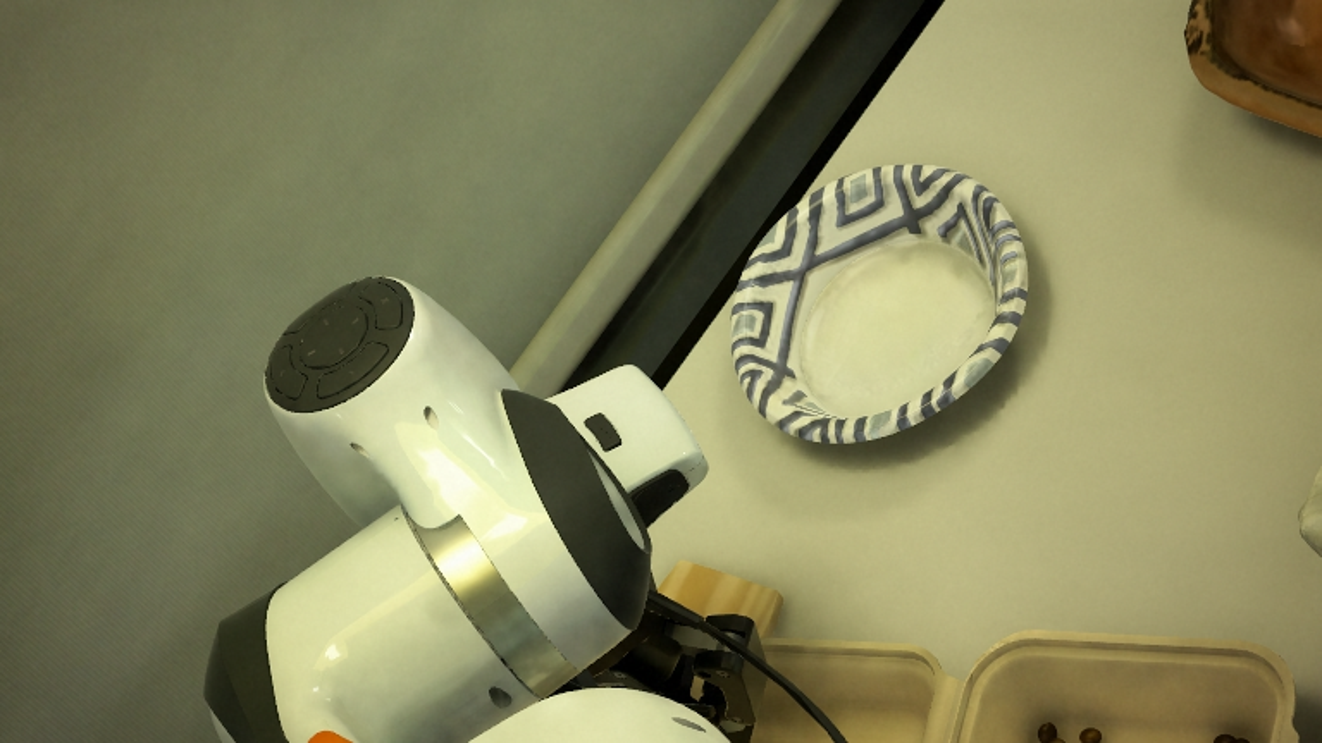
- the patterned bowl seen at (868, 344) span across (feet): 0.5
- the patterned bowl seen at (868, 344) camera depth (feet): 6.9
